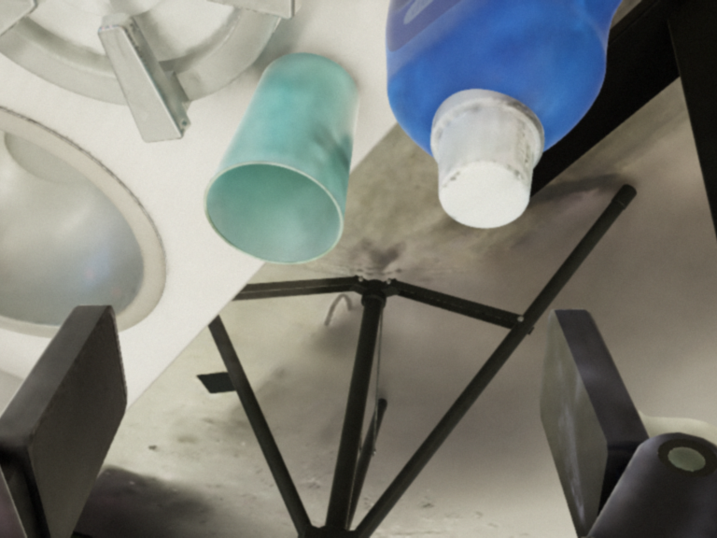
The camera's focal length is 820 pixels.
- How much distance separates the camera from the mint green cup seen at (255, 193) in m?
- About 0.301 meters.
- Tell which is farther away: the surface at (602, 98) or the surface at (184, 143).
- The surface at (602, 98).
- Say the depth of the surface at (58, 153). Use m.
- About 0.353 meters.
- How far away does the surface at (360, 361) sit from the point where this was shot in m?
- About 0.938 meters.
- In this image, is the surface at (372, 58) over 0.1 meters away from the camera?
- Yes.
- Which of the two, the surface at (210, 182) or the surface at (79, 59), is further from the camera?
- The surface at (79, 59).
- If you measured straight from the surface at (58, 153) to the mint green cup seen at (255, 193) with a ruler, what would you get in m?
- About 0.107 meters.
